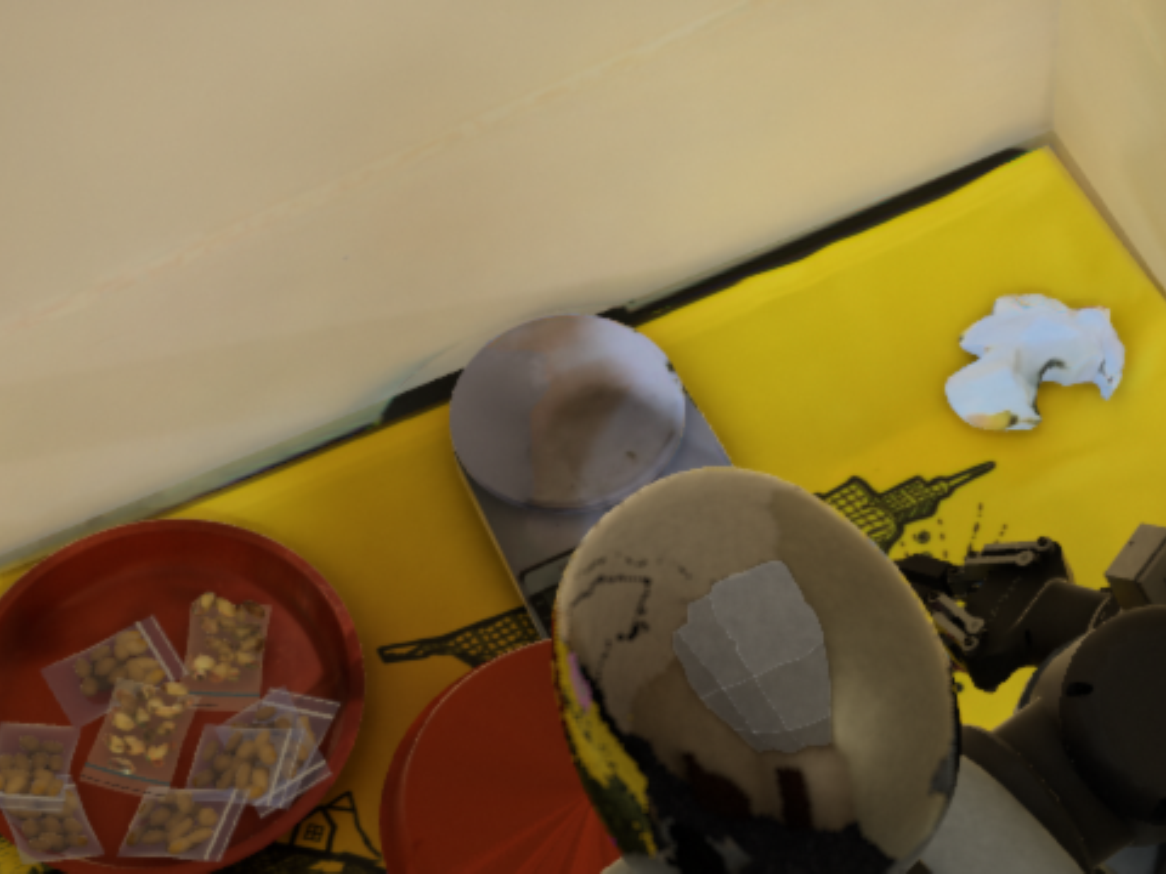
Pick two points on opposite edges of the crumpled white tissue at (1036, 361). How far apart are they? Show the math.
Actual size: about 9.4 cm
Edges: (976, 361), (1124, 361)
Apparent size = 1124 - 976 = 148 px
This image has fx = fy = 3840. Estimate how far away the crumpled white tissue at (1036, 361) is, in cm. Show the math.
Depth = focal length * actual size / apparent size = 3840 * 9.4 / 148 = 243.9 cm
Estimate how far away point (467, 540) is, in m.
2.412
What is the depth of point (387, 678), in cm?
235.9
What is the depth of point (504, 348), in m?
2.455
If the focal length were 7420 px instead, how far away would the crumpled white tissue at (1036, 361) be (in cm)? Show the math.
Depth = focal length * actual size / apparent size = 7420 * 9.4 / 148 = 471.3 cm
